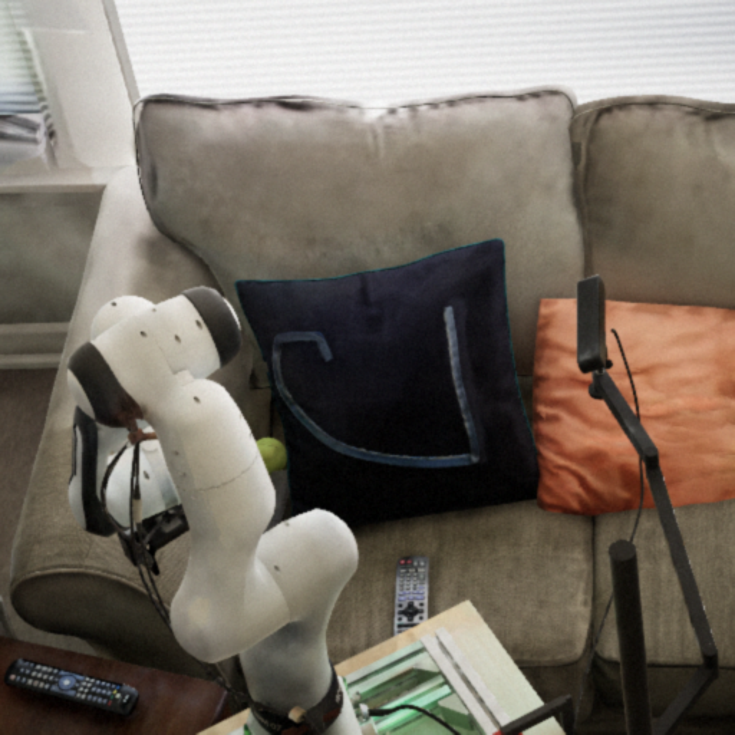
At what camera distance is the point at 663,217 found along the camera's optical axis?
411.1cm

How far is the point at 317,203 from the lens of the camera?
4187mm

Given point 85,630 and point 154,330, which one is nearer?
point 154,330

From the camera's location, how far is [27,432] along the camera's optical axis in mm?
5029

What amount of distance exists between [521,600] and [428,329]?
1.453ft

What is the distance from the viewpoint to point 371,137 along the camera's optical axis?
418.0cm

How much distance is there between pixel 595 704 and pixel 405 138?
0.942m

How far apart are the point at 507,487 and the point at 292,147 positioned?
25.45 inches

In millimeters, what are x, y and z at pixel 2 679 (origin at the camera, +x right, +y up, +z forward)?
(-543, -464, 3881)

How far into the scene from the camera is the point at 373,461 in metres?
4.075

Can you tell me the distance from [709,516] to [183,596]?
3.715 feet

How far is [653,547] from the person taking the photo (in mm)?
4020

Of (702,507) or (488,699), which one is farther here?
(702,507)

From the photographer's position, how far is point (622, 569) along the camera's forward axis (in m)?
2.969

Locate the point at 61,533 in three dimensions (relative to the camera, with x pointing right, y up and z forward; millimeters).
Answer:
(-456, -247, 3890)

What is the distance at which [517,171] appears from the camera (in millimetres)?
4142

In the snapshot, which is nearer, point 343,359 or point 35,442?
point 343,359
